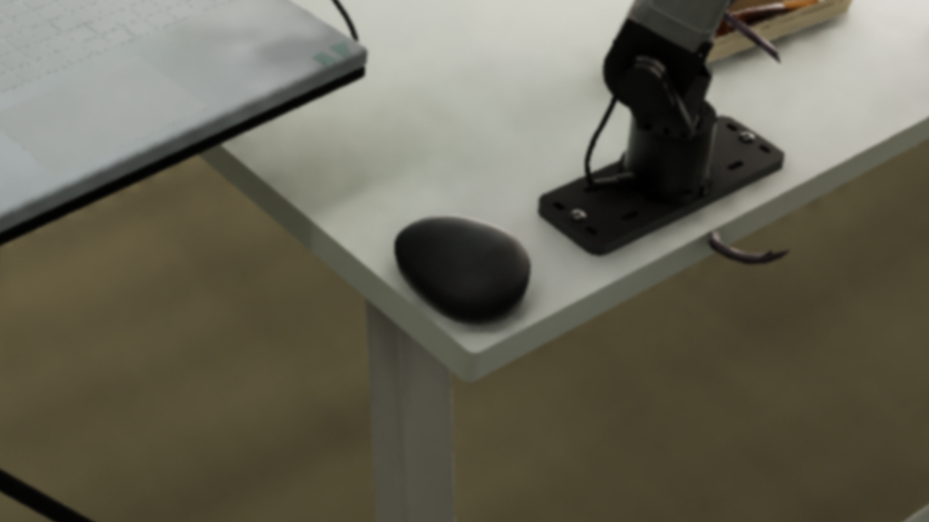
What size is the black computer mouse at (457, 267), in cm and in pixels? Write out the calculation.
Actual size ≈ 9.8 cm
Edges: (394, 247), (525, 290)
Size in the image = √((525 − 394)² + (290 − 247)²) = 138 px
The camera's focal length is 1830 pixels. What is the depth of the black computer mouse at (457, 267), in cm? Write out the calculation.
Depth = focal length × actual size / size in the image = 1830 × 9.8 / 138 = 130.0 cm
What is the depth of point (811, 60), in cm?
153.4
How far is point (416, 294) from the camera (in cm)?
124.6
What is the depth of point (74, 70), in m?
1.238
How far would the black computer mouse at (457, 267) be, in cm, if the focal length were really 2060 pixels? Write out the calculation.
Depth = focal length × actual size / size in the image = 2060 × 9.8 / 138 = 146.3 cm
